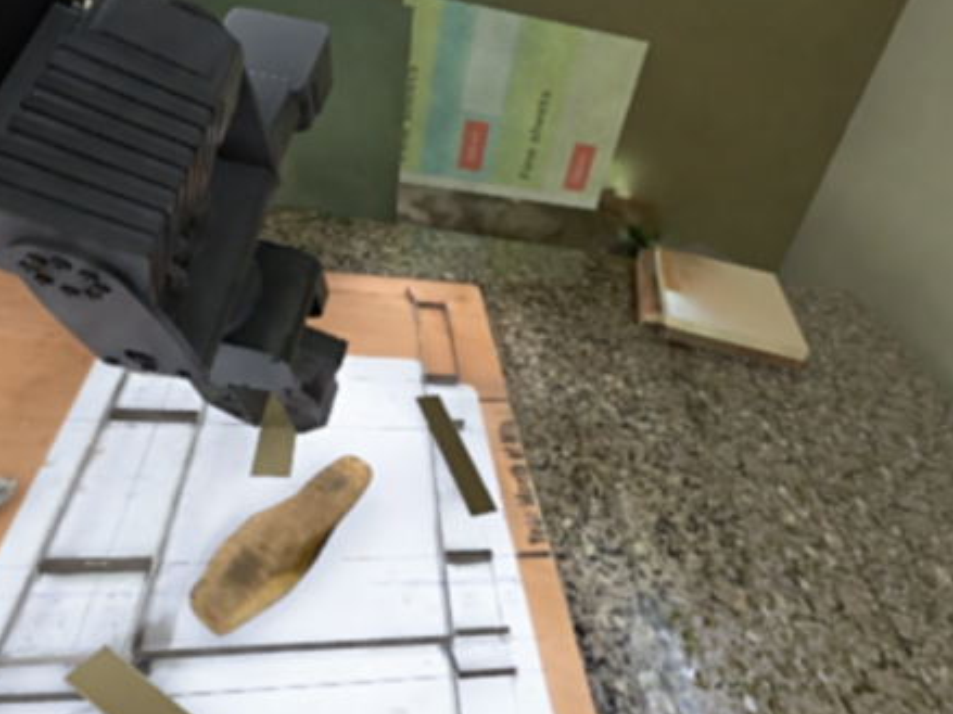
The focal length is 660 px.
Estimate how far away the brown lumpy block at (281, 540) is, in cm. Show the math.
Physical span ~ 14.5 cm
Edge pixels: (200, 622), (363, 460)
Span in the image = sqrt((363 - 200)**2 + (622 - 460)**2) = 230 px
Depth = focal length * physical span / span in the image = 660 * 14.5 / 230 = 41.6 cm
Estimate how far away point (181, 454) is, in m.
0.493
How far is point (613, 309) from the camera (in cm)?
84.4
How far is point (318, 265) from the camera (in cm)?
30.4
